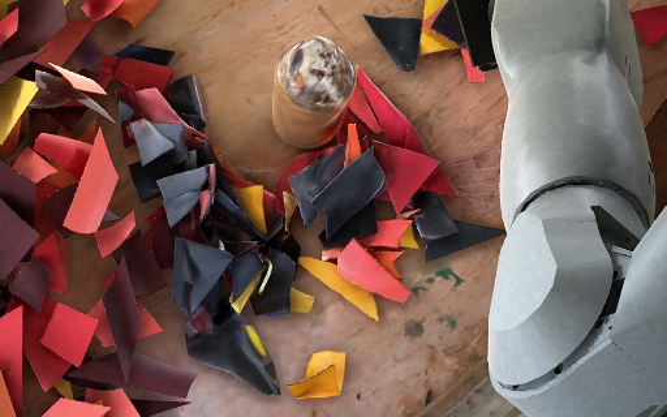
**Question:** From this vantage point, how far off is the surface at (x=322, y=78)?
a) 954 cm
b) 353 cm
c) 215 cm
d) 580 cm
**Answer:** c) 215 cm

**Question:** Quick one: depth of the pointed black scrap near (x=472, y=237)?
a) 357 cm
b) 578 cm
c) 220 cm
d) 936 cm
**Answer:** c) 220 cm

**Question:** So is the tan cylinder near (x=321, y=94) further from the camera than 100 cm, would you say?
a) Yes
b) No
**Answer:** a) Yes

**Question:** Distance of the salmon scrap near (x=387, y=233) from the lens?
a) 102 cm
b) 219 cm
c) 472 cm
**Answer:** b) 219 cm

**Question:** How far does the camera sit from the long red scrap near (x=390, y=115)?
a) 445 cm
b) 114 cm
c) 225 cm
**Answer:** c) 225 cm

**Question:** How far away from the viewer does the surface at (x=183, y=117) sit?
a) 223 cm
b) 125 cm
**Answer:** a) 223 cm

